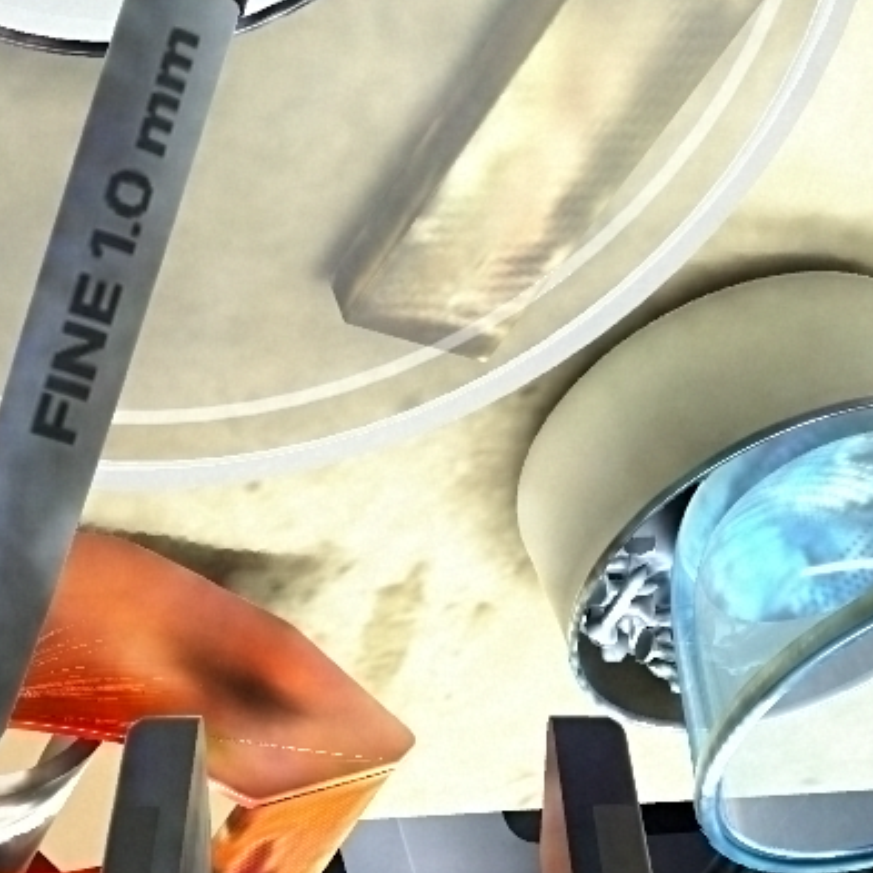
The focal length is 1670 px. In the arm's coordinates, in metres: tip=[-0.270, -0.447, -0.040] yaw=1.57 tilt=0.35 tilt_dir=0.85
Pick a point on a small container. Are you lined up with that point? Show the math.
Small container: at (796, 340)
Spot straight below the gripper: (247, 368)
Offset right in the picture ≈ 0.092 m
Offset up in the picture ≈ -0.051 m
Picture right, in the arm's axes = (cos(yaw), sin(yaw)) = (cos(1.57), sin(1.57)) = (0.001, 1.000)
Picture up, in the arm's axes = (-sin(yaw), cos(yaw)) = (-1.000, 0.001)
Move = offset right × picture right + offset up × picture up = 0.092 × (0.001, 1.000) + (-0.051) × (-1.000, 0.001) = (0.051, 0.092) m
Target = tip + move = (-0.270, -0.447) + (0.051, 0.092) = (-0.219, -0.355) m
Distance to move = √(0.051² + 0.092²) = 0.105 m
Lined up (within 0.02 m)? 0.105 ≥ 0.02, so no
